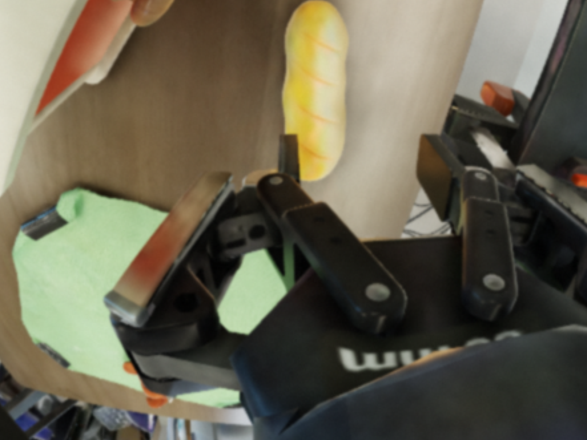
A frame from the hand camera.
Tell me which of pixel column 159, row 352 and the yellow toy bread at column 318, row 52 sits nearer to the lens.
Pixel column 159, row 352 is closest.

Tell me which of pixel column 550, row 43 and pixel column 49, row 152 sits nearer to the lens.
Pixel column 49, row 152 is closest.

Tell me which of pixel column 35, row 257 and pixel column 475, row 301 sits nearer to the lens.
Pixel column 475, row 301 is closest.

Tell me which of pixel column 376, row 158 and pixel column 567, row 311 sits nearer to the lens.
Pixel column 567, row 311 is closest.

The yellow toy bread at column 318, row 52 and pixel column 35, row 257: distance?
Around 27.8 centimetres, point to point.

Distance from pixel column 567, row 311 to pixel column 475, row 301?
Best guess: 2.6 centimetres.

